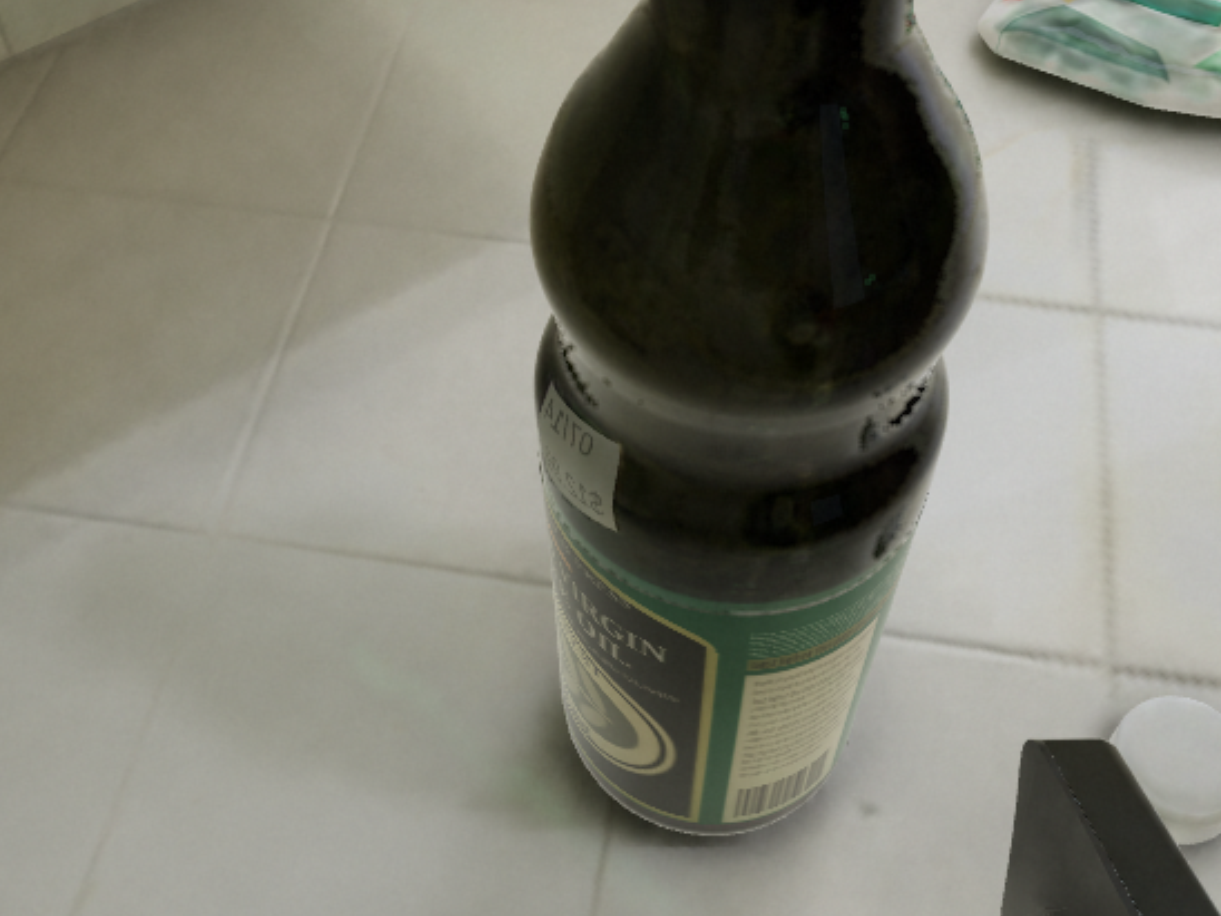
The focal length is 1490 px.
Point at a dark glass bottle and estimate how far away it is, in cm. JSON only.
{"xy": [787, 79], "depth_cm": 16.7}
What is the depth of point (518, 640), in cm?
35.3
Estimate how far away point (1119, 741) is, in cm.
32.3
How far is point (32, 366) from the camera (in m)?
0.406
